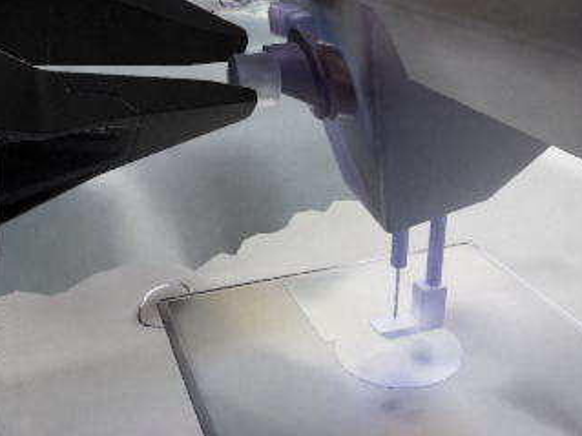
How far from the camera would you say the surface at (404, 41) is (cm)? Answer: approx. 17.1 cm
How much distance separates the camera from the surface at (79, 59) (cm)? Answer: approx. 20.6 cm
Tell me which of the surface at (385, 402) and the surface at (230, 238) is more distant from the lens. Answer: the surface at (230, 238)
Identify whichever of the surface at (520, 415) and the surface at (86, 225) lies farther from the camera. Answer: the surface at (86, 225)
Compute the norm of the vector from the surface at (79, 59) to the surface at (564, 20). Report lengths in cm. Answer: approx. 14.5 cm
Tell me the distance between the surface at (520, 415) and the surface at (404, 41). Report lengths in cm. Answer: approx. 15.4 cm
